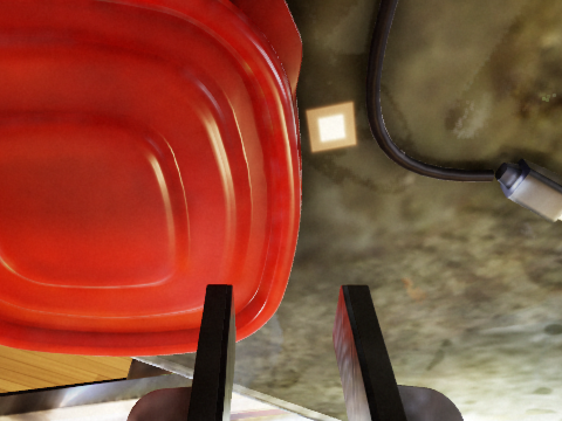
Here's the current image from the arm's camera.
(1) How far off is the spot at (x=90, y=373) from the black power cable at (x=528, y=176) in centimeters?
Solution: 196.8
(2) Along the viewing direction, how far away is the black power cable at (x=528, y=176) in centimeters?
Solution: 14.1
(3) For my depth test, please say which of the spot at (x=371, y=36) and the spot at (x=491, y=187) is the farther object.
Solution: spot at (x=491, y=187)
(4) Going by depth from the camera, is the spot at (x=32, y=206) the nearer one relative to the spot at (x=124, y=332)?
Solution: yes
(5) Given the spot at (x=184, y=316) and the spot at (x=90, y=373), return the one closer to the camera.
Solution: spot at (x=184, y=316)
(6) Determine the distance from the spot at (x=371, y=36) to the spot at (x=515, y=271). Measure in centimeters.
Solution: 12.2
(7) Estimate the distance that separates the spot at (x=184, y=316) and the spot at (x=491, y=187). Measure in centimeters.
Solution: 13.5
